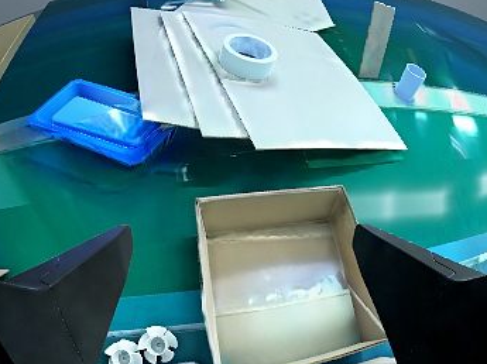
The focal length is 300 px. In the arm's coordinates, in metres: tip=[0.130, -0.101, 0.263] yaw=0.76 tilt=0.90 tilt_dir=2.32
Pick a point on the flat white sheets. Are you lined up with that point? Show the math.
Flat white sheets: at (179, 89)
Going straight down, the gripper lands at: (227, 318)
Gap right in the picture ≈ -0.072 m
Gap up in the picture ≈ 0.320 m
Picture right, in the arm's axes = (cos(yaw), sin(yaw)) = (cos(0.76), sin(0.76)) = (0.725, 0.689)
Picture up, in the arm's axes = (-sin(yaw), cos(yaw)) = (-0.689, 0.725)
Move = gap right × picture right + gap up × picture up = -0.072 × (0.725, 0.689) + 0.320 × (-0.689, 0.725) = (-0.273, 0.182) m
Target = tip + move = (0.130, -0.101) + (-0.273, 0.182) = (-0.143, 0.081) m
Length of the move = √((-0.273)² + 0.182²) = 0.328 m
Lined up (within 0.02 m)? 0.328 ≥ 0.02, so no
